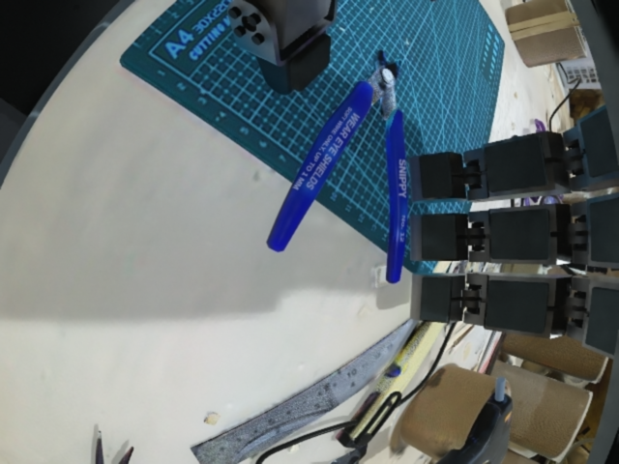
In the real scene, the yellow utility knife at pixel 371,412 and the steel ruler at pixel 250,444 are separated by 7.5 centimetres, point to point.
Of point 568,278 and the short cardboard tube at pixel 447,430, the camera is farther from the short cardboard tube at pixel 447,430.
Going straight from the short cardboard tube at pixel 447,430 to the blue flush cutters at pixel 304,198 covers 18.5 centimetres.
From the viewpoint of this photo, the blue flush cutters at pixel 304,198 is 12.0 centimetres away.
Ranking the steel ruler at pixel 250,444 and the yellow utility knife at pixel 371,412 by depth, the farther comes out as the yellow utility knife.
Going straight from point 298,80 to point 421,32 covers 13.1 centimetres.
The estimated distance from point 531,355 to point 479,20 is 36.4 centimetres.
